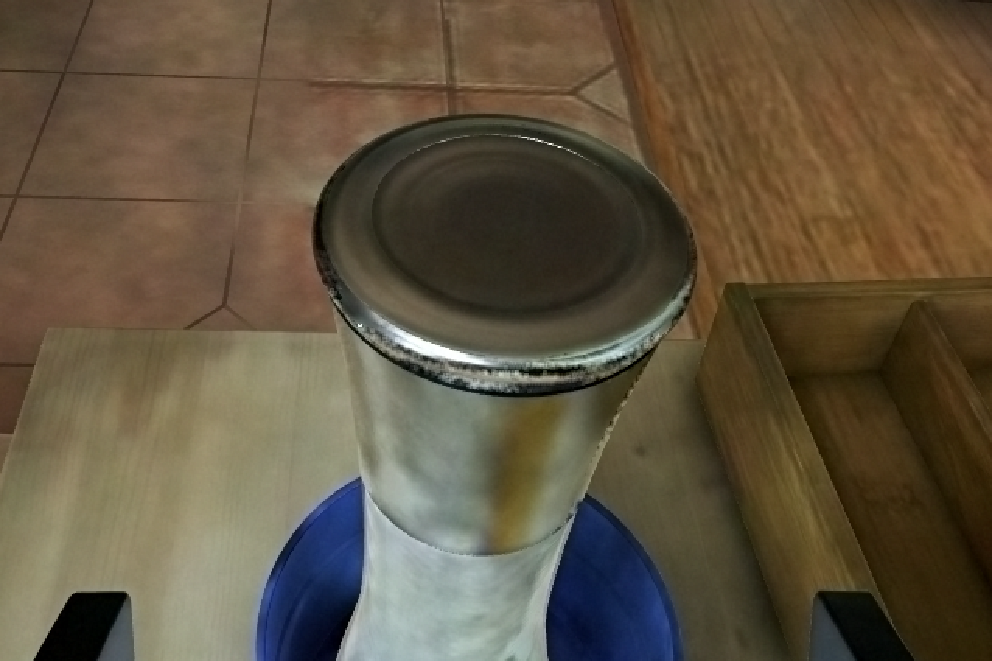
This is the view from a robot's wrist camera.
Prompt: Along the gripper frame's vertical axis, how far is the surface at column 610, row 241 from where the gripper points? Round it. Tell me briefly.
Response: It's 4 cm up in the gripper's frame.

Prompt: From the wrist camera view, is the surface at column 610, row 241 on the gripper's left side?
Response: no

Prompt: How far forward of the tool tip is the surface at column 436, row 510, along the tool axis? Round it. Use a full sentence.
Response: Counting only the direction the gripper points, the surface at column 436, row 510 is ahead of the jaw tips by 4 cm.

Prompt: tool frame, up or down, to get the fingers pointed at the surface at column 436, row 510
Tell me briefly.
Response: Move the gripper down.

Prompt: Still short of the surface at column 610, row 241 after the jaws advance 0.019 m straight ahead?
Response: yes

